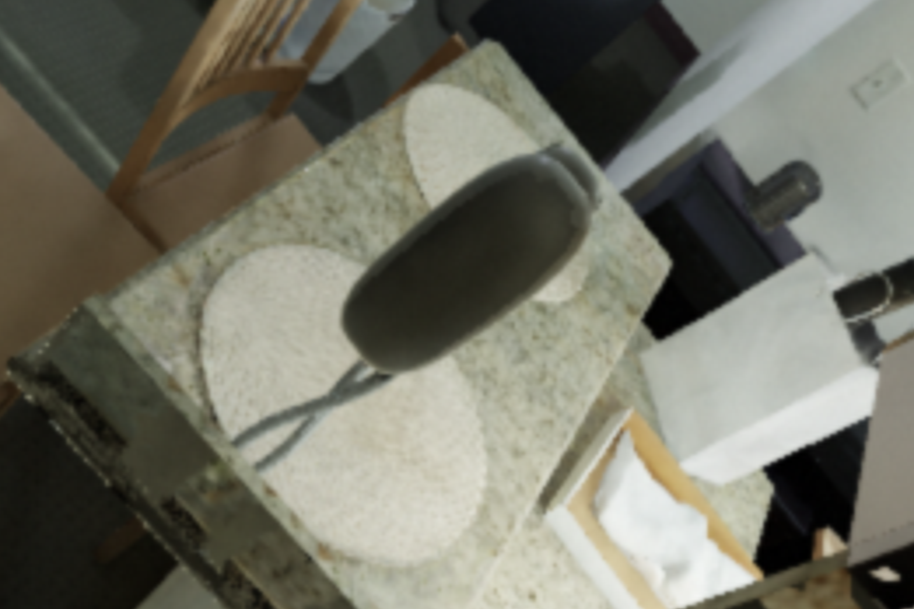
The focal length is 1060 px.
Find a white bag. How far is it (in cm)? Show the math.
Position in the image: (737, 358)
Opposite edges: (741, 294), (814, 440)
Size in the image = √((814 - 741)² + (440 - 294)²) = 163 px
Real size ≈ 26.8 cm
Depth = focal length · real size / size in the image = 1060 · 26.8 / 163 = 174.3 cm
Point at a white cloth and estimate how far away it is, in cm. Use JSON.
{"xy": [653, 530], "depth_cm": 155.1}
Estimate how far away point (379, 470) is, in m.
1.14
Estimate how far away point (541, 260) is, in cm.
64.2
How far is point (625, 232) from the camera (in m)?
1.78
